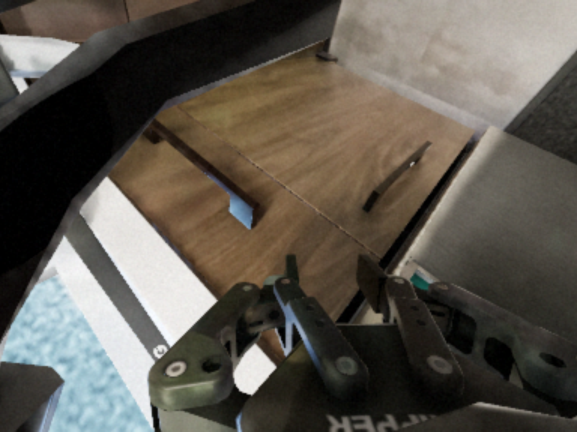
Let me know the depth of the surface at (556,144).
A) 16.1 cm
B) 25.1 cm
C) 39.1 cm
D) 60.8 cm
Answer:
D
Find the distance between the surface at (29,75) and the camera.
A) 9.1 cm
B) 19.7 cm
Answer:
B
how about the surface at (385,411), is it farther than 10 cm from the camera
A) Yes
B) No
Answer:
B
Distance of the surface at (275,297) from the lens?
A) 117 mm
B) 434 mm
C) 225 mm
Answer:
A
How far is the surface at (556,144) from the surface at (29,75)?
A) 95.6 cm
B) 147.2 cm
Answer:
A
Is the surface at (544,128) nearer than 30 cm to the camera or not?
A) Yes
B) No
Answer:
B
